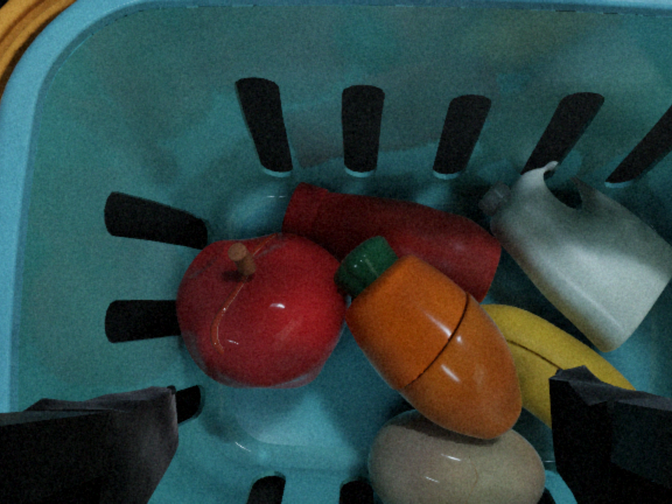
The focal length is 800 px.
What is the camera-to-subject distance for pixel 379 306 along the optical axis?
254mm

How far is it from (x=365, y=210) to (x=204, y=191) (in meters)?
0.06

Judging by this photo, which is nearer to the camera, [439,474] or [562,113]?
[439,474]

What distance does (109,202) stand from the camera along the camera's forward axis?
1.045ft

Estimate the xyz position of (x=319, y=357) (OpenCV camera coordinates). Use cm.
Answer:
(-0.6, 3.5, 26.6)

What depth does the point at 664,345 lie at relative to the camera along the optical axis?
1.002ft

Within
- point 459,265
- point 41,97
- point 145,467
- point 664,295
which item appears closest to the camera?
point 145,467

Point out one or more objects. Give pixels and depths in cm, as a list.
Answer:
- red round toy food [229, 320]: 25.5 cm
- orange toy food [457, 368]: 24.7 cm

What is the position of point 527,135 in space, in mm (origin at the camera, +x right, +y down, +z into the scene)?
(63, -38, 262)

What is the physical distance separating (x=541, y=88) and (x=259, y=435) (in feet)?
0.55

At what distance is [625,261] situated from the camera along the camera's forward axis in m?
0.28

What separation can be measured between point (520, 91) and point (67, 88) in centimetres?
12.4

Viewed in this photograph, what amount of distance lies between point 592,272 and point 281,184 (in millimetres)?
121

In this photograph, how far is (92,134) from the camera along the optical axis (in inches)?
8.43

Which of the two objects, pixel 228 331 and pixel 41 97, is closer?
pixel 41 97

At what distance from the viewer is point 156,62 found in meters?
0.21

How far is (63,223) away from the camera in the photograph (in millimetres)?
205

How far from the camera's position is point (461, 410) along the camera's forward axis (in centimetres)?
25.0
